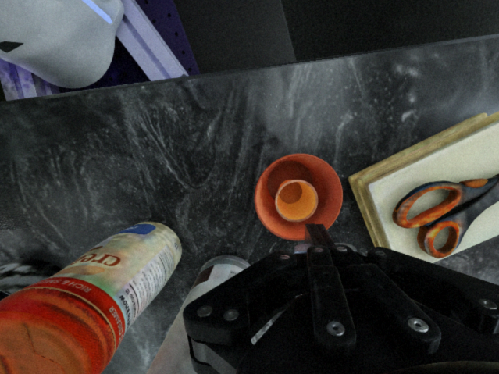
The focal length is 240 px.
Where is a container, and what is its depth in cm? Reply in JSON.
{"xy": [74, 343], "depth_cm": 13.4}
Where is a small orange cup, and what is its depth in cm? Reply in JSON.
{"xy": [294, 208], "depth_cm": 26.9}
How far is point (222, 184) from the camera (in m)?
0.278
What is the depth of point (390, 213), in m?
0.233
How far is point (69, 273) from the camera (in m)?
0.168
